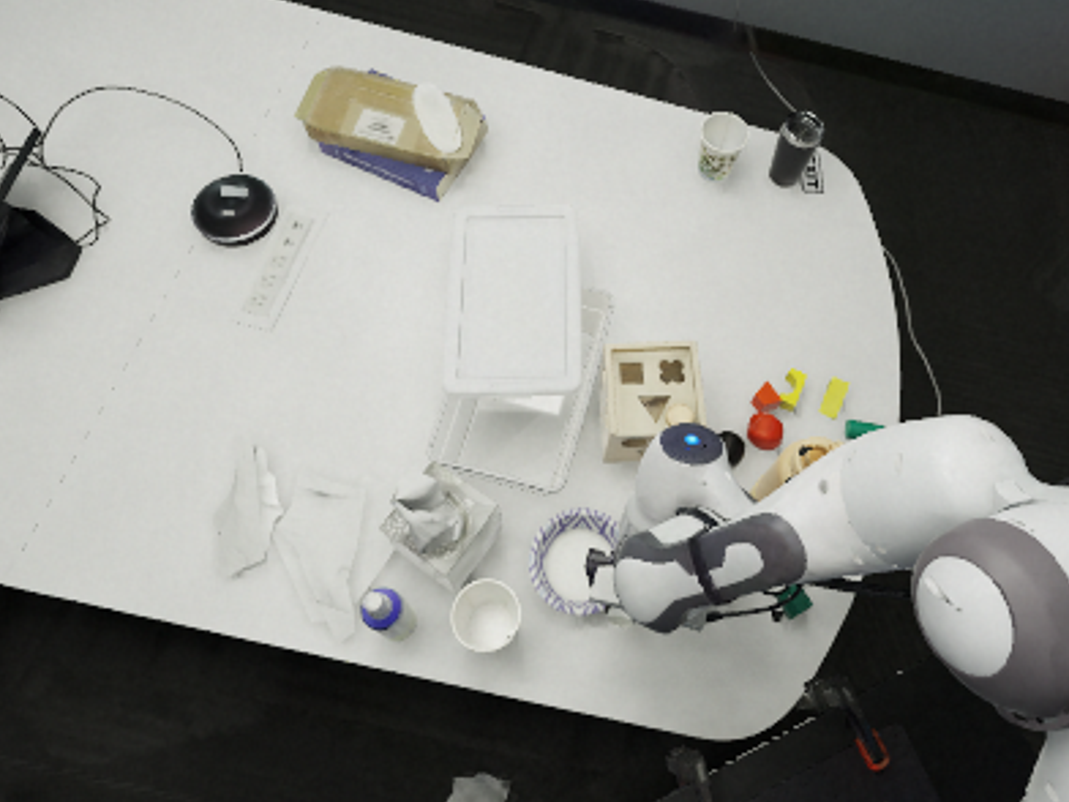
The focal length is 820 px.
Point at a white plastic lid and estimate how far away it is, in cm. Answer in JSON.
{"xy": [538, 293], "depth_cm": 126.0}
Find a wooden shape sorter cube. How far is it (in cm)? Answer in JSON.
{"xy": [625, 372], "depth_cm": 128.6}
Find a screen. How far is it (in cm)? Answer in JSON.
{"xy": [31, 260], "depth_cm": 130.8}
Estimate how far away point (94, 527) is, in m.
1.162
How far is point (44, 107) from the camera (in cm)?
148.0
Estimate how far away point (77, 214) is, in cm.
138.7
